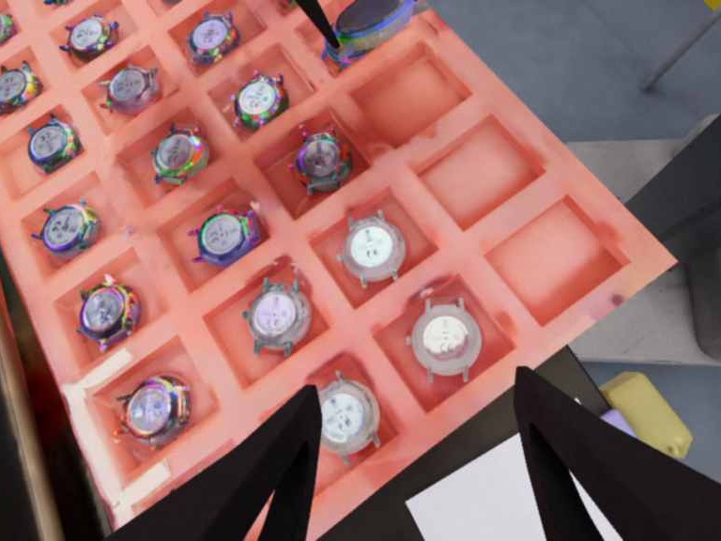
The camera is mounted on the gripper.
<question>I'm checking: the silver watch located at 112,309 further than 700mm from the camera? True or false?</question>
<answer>False.</answer>
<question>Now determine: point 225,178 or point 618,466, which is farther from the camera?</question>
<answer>Point 225,178.</answer>
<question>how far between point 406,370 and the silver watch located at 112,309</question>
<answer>204mm.</answer>
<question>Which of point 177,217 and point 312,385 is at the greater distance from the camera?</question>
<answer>Point 177,217.</answer>
